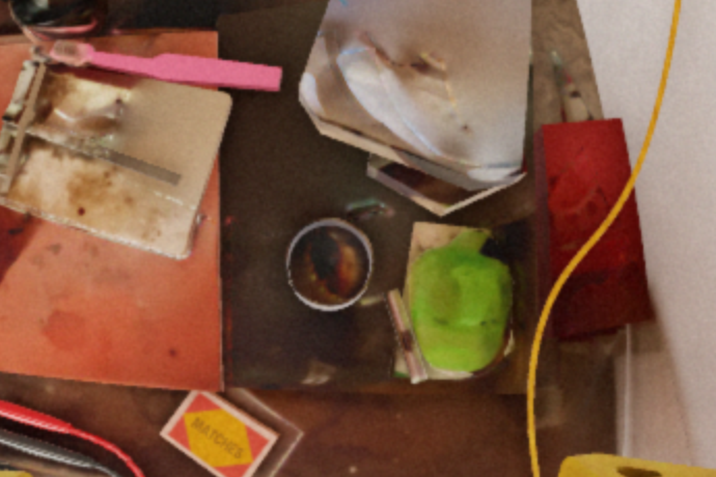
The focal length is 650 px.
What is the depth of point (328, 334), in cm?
32.0
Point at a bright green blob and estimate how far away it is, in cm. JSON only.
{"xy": [451, 343], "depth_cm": 30.3}
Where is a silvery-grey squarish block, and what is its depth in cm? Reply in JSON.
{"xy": [422, 50], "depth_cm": 30.9}
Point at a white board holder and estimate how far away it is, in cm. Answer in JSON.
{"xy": [142, 146], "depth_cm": 33.5}
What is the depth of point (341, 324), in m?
0.32
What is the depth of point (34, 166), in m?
0.34
